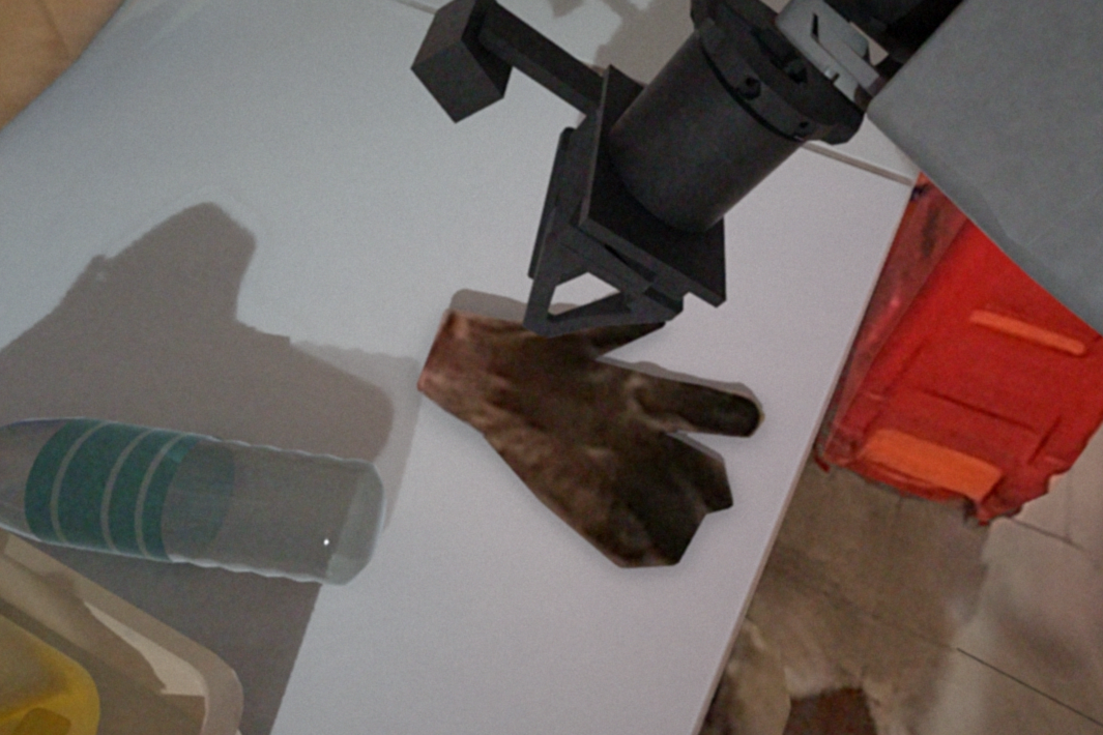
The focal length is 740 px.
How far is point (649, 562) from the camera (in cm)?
35.6
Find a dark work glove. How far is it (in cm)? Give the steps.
Location: (547, 413)
Edge pixels: (491, 316), (719, 511)
Size in the image = sqrt((719 - 491)**2 + (511 - 316)**2) = 300 px
Actual size ~ 16.6 cm
Depth = focal length * actual size / size in the image = 740 * 16.6 / 300 = 40.9 cm
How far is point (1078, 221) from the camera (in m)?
0.17
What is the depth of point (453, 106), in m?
0.26
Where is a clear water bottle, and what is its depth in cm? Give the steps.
Location: (100, 508)
Edge pixels: (153, 559), (172, 430)
Size in the image = sqrt((172 - 153)**2 + (559 - 430)**2) = 130 px
Actual size ~ 5.5 cm
Depth = focal length * actual size / size in the image = 740 * 5.5 / 130 = 31.3 cm
